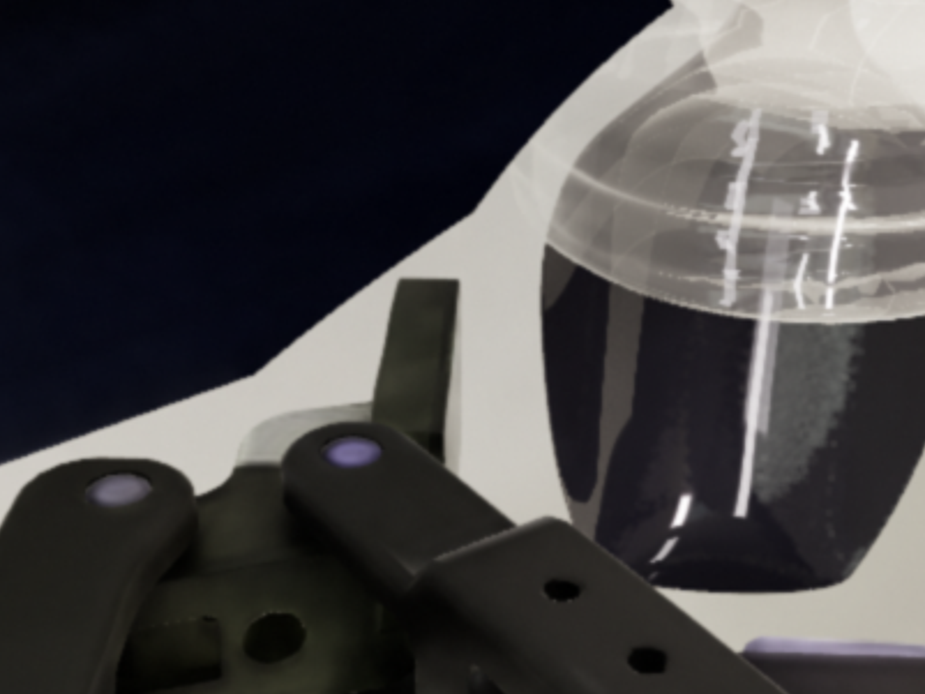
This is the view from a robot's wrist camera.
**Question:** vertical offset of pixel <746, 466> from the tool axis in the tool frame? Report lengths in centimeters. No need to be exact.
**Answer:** It's 3 cm down.

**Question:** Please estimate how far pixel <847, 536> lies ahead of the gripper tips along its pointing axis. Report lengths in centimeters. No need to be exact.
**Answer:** Approx. 2 cm.

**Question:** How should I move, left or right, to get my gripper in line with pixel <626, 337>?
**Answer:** Left, that's it.

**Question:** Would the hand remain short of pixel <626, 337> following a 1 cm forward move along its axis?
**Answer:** yes

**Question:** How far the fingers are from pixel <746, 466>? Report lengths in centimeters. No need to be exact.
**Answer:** I'd put it at 4 cm.

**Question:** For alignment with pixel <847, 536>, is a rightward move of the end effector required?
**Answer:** yes

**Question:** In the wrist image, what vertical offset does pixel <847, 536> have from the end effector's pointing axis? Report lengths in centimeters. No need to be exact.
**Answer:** Go 4 cm down.

